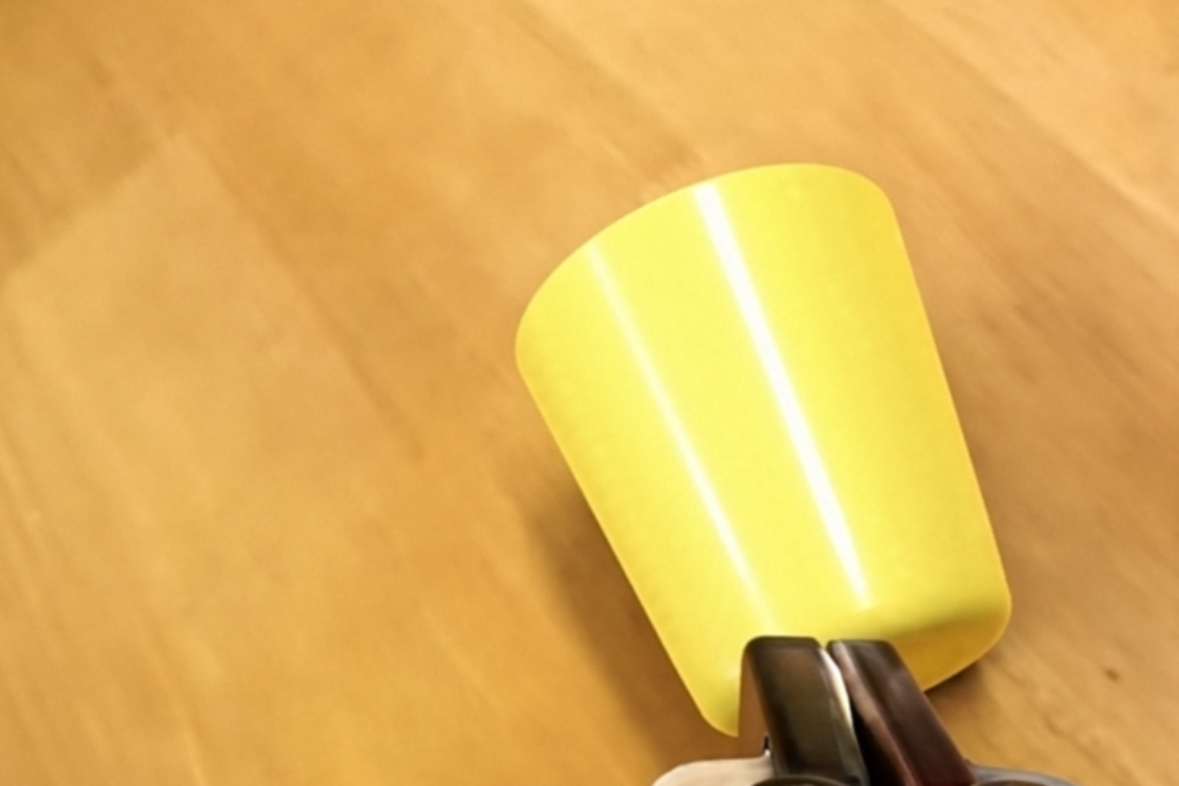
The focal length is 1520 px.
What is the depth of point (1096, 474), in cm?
29.2
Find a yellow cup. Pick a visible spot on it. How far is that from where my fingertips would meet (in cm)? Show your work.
Where the fingertips would meet: at (813, 720), depth ≈ 17.0 cm
Yellow cup: at (713, 318), depth ≈ 25.5 cm
Ahead = object depth - fingertip depth = 25.5 - 17.0 = 8.5 cm
Right of the fingertips ≈ 0.1 cm
Down from the fingertips ≈ -5.9 cm
Total distance = √(ahead² + right² + down²) = √(8.5² + 0.1² + (-5.9)²) = 10.3 cm
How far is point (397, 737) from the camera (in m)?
0.332
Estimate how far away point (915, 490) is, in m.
0.248
